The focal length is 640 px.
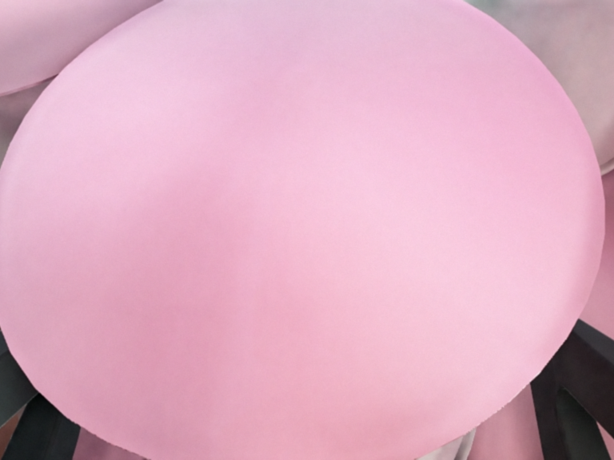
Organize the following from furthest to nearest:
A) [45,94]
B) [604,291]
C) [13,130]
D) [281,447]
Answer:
[604,291] > [13,130] > [45,94] > [281,447]

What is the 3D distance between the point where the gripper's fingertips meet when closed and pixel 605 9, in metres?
0.09

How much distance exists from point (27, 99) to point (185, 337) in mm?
67

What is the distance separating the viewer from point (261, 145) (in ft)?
0.22

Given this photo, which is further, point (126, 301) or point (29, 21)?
point (29, 21)

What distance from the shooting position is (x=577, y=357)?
96mm

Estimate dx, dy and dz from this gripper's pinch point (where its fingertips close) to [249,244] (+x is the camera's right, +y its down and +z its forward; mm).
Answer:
(-7, -16, -52)

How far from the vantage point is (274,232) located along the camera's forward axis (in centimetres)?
6.5

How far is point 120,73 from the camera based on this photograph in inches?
3.29

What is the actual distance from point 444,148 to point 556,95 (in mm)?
24

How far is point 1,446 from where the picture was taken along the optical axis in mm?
134

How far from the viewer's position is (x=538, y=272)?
0.224 ft

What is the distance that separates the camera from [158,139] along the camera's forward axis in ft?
0.24

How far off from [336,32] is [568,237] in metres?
0.04

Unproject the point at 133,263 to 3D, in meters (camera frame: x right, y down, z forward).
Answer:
(-0.018, 0.004, 0.067)

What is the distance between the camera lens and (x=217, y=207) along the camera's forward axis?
66 millimetres

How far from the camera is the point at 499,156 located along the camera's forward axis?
0.243 ft

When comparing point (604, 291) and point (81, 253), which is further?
point (604, 291)

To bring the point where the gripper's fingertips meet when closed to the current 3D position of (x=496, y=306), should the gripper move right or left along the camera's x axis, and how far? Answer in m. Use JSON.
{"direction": "right", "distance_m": 0.018}

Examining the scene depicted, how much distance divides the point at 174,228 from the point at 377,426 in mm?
28

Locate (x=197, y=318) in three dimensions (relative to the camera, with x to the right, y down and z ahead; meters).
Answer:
(-0.011, 0.009, 0.064)

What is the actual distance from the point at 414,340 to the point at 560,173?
0.03 metres

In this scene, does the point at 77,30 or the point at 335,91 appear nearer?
the point at 335,91

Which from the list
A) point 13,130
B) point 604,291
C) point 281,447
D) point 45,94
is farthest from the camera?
point 604,291

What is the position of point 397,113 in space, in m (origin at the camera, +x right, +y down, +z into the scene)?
(0.010, -0.013, 0.072)

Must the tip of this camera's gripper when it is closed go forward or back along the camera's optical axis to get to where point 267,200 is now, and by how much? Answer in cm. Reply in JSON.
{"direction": "back", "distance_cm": 5.1}

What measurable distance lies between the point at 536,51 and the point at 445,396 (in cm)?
10.2
